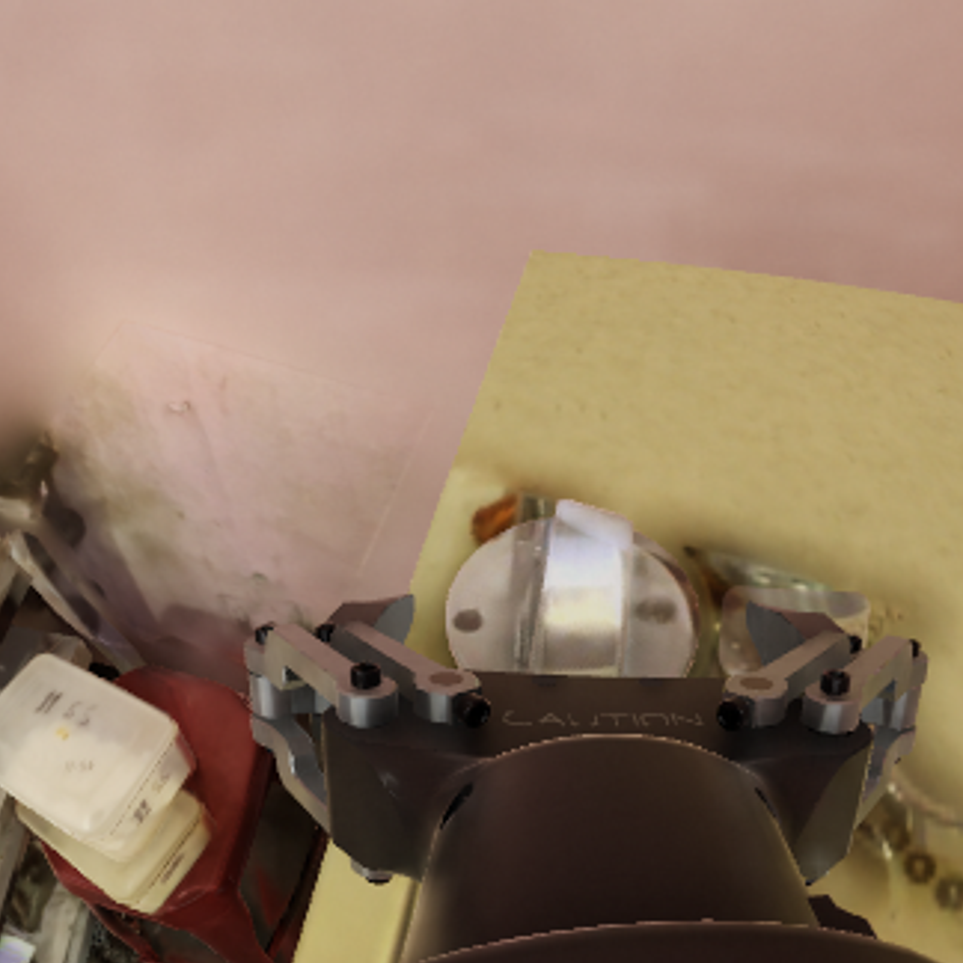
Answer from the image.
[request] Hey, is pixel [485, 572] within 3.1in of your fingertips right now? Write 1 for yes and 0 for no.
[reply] 1
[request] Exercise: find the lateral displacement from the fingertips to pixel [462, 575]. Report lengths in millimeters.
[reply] Best guess: 39mm left.
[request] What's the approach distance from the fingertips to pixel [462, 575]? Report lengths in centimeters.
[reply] About 2cm along the axis.
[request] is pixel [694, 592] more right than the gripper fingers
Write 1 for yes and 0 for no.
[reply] 1
